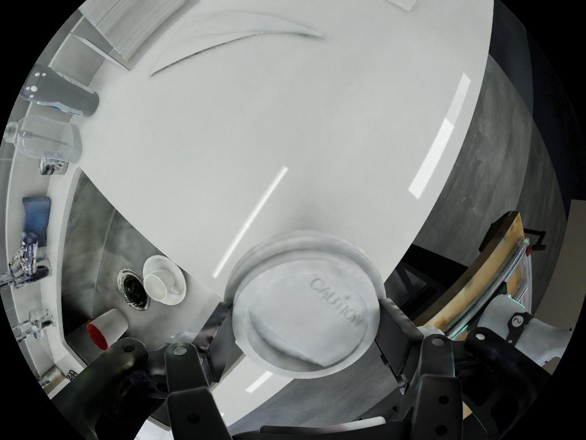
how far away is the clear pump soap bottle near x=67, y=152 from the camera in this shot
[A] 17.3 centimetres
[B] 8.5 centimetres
A
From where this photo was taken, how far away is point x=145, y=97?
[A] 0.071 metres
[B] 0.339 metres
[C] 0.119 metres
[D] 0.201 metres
D
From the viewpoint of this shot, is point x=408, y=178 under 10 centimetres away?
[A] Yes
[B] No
B
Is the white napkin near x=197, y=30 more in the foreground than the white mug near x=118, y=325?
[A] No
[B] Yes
B
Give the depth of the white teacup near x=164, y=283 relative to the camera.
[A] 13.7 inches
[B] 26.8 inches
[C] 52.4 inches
A
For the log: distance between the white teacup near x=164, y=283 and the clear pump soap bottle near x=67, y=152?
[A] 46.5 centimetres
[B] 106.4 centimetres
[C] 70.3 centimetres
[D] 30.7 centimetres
D
